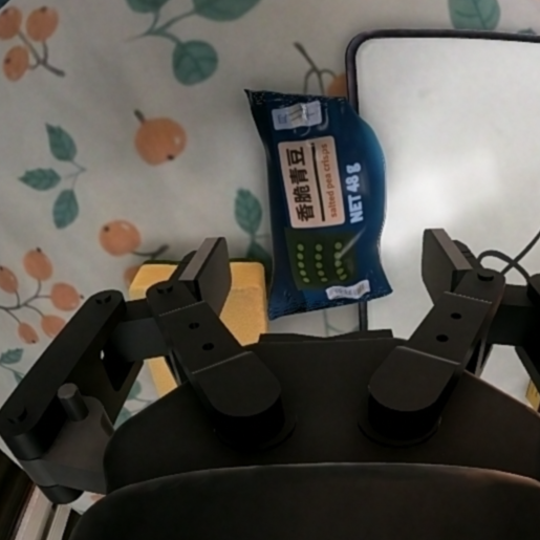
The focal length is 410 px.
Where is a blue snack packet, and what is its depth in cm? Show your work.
Location: (343, 232)
Opposite edges: (268, 203), (386, 191)
Apparent size = √((386 − 268)² + (203 − 191)²) = 119 px
True size ≈ 5.5 cm
Distance = focal length × true size ÷ apparent size = 410 × 5.5 ÷ 119 = 18.9 cm
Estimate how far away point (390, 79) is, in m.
0.189
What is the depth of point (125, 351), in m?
0.104
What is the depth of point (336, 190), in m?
0.178
